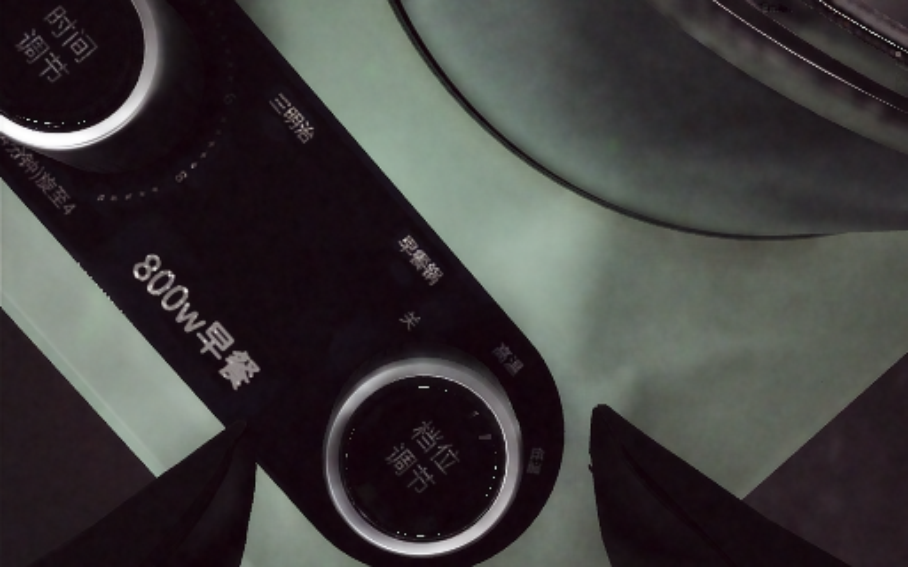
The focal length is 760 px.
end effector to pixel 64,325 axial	1.8 centimeters.
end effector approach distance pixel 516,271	2.1 centimeters.
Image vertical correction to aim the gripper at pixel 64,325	Up.
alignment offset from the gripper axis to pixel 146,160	4.8 centimeters left, 4.3 centimeters up.
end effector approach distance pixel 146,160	2.5 centimeters.
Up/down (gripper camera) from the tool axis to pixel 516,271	Up.
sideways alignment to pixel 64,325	6.4 centimeters left.
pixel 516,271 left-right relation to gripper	Right.
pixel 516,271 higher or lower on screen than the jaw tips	Higher.
